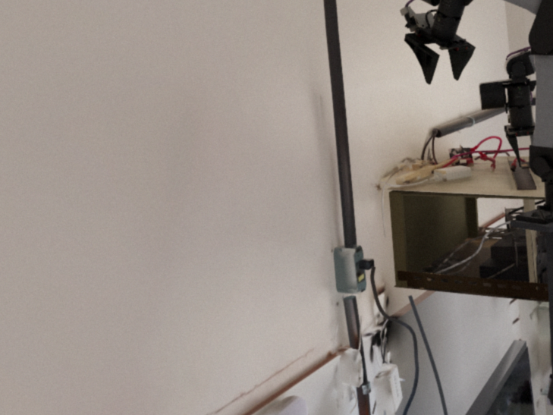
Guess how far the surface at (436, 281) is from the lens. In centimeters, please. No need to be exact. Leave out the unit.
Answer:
230
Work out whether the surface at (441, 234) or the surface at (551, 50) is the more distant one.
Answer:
surface at (441, 234)
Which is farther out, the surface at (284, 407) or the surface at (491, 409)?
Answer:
surface at (491, 409)
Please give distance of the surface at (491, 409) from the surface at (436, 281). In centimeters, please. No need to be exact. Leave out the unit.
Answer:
59
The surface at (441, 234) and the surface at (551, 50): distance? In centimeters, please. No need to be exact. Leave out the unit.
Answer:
94
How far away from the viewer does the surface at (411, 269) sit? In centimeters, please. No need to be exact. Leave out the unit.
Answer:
245
